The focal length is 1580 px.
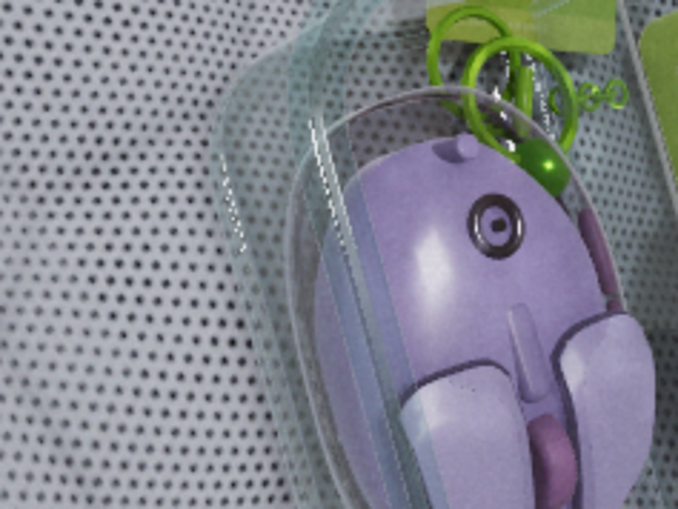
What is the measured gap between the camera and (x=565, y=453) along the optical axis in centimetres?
27.0

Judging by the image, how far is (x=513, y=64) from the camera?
30.1 centimetres

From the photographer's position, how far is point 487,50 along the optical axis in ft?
0.969

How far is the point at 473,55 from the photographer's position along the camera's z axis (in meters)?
0.295

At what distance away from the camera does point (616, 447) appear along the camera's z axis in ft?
0.914

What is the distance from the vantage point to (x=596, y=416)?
0.275 meters
